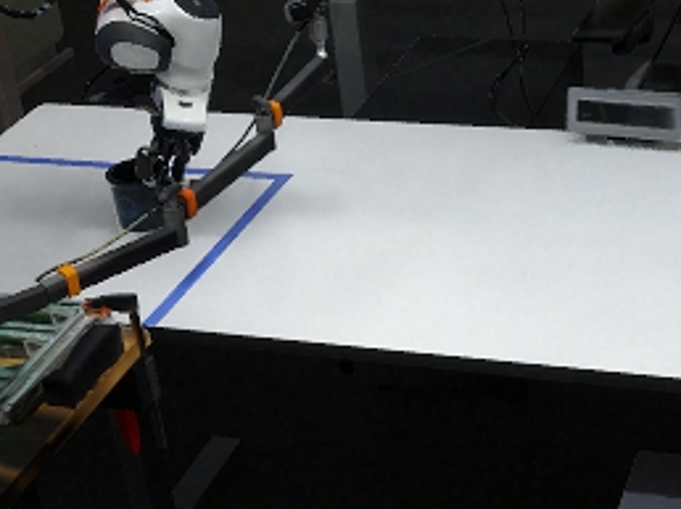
* **the surface at [645, 154] depth estimate (metres):** 2.63
* **the surface at [54, 138] depth estimate (metres):** 2.98
* **the surface at [384, 336] depth estimate (metres):** 2.20
* **the surface at [180, 1] depth estimate (metres):** 2.31
* **the surface at [106, 93] depth estimate (metres):** 2.41
* **the surface at [597, 14] depth estimate (metres):** 3.36
* **line length the surface at [143, 56] to the surface at [54, 138] (metres):** 0.70
